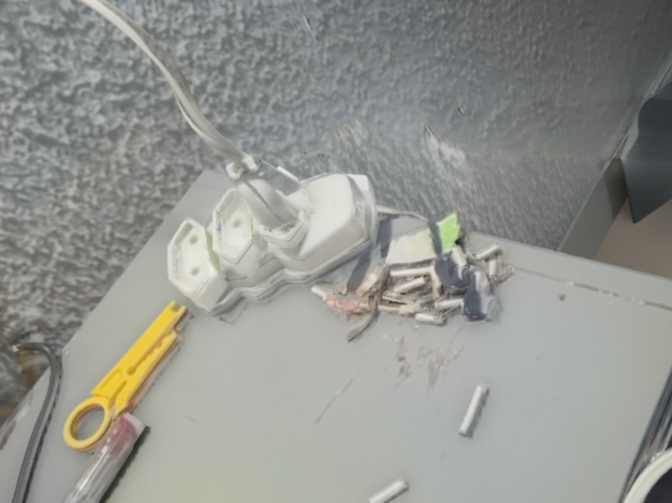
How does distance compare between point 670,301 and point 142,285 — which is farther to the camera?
point 142,285

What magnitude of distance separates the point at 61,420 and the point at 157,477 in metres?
0.077

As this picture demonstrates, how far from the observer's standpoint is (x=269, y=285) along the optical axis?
0.381 m

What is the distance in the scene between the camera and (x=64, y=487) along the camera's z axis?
0.363m

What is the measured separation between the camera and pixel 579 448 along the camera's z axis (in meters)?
0.281

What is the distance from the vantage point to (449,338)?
1.088 feet

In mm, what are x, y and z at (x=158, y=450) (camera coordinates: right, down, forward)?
(-84, 94, 355)

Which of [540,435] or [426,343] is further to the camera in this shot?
[426,343]

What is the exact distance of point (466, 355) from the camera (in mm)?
323

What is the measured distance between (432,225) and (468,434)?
10.5cm

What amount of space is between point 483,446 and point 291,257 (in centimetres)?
12.8

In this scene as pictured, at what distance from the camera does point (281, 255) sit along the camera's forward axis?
369mm

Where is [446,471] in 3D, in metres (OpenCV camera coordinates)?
(0.043, 0.087, 0.295)

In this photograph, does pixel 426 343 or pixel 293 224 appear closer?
pixel 426 343

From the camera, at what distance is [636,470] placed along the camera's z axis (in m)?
0.275

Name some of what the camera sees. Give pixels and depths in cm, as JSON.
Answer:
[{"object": "small white cylinder", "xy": [382, 497], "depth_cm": 29.5}, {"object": "white plug", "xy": [272, 191], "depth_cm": 35.1}, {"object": "yellow wire stripper", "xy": [127, 374], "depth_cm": 38.3}]

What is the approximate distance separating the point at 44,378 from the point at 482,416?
0.247 metres

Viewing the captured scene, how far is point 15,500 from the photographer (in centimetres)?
36.3
